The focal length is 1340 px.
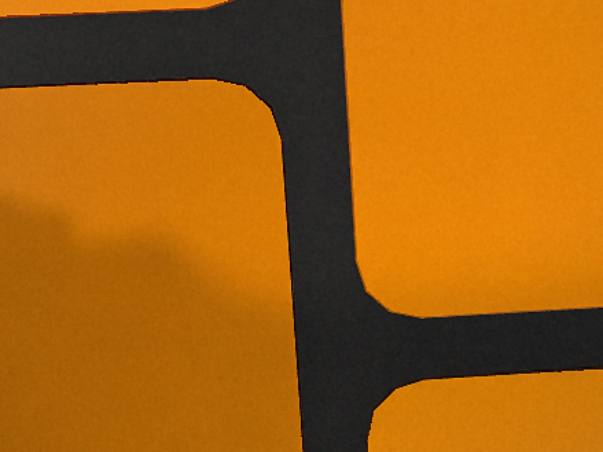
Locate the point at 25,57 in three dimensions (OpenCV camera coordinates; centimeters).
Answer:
(-1.2, -0.7, 5.8)

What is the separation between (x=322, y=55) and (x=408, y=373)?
0.58 inches

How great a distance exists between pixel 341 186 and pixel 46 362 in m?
0.015

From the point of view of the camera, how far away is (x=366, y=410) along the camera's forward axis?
2.41 inches

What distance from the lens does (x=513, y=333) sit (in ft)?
0.198

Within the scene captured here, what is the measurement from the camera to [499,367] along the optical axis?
2.39 inches

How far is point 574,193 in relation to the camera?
0.059 m

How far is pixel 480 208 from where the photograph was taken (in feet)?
0.193

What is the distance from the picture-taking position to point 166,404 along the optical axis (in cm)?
6.1

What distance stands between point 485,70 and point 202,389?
0.019m

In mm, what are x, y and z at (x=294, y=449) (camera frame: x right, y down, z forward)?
(0, 10, 61)

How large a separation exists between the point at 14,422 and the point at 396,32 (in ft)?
0.080

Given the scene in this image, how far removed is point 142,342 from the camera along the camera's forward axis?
2.38 inches

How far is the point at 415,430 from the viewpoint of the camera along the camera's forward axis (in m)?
0.061

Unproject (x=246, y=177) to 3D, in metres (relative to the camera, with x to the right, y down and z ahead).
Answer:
(-0.002, -0.002, 0.059)

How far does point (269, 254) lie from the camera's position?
0.060 metres
